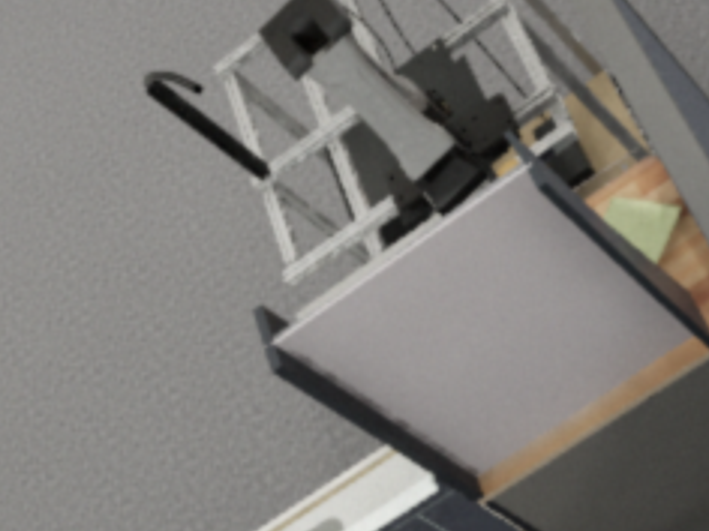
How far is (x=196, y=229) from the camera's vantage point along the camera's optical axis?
3442 mm

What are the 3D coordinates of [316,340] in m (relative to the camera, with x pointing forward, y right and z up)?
(1.761, -0.039, -0.078)

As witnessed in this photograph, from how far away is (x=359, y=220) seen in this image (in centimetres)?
233.8

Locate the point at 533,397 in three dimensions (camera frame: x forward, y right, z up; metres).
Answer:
(1.949, 0.206, -0.152)

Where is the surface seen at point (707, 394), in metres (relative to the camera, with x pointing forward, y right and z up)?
(1.993, 0.417, -0.153)

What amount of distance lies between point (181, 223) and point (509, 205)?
73.24 inches

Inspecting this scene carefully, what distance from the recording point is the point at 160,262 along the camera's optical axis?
136.28 inches

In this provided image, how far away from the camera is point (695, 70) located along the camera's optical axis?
9.463 feet

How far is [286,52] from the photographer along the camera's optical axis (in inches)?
74.91

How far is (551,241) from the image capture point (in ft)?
5.736

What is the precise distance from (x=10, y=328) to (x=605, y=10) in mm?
2048

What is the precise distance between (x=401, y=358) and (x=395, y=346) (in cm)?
2.4

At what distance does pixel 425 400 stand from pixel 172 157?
70.68 inches

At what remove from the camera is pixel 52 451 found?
340.0 cm

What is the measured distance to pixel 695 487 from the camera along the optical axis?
2145 mm

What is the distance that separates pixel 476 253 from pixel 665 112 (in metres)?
0.273

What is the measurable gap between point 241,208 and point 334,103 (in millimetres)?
281

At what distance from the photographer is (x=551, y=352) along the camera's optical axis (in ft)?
6.212
